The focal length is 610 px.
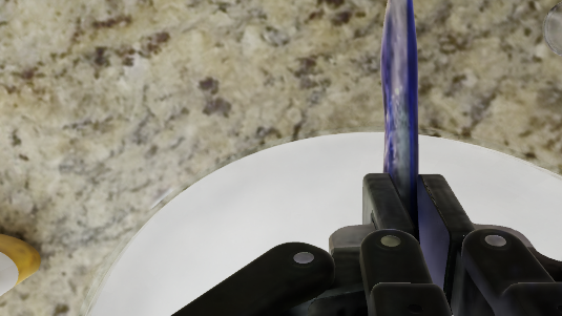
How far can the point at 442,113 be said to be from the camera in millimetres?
289

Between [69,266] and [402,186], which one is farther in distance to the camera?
[69,266]

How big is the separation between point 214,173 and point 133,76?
0.071 m

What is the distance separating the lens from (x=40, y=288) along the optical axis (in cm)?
29.3

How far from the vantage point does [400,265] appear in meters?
0.115

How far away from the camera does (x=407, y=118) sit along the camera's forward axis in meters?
0.173

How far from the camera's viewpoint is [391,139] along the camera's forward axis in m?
0.172

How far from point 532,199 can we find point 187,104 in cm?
20.2

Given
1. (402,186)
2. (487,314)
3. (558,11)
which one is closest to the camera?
(487,314)

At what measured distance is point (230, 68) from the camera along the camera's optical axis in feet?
0.948

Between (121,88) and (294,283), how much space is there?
203 millimetres

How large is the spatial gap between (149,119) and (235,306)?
19.9 cm

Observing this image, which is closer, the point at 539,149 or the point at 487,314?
the point at 487,314

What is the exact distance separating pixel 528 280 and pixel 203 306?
0.058m

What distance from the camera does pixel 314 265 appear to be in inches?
4.59

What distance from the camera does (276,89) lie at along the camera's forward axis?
0.289 metres

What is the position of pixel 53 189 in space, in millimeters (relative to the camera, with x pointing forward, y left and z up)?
(292, 110, -15)

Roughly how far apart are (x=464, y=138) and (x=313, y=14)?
9.3cm

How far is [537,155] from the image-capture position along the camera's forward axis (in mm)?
289

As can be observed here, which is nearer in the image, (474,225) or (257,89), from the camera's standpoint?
(474,225)

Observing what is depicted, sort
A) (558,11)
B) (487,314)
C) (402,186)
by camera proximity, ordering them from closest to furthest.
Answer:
(487,314)
(402,186)
(558,11)

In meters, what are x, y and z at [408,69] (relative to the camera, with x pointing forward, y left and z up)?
(0.176, -0.037, 0.026)

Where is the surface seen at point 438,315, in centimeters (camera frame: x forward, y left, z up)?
(9.3, -2.4, -2.4)
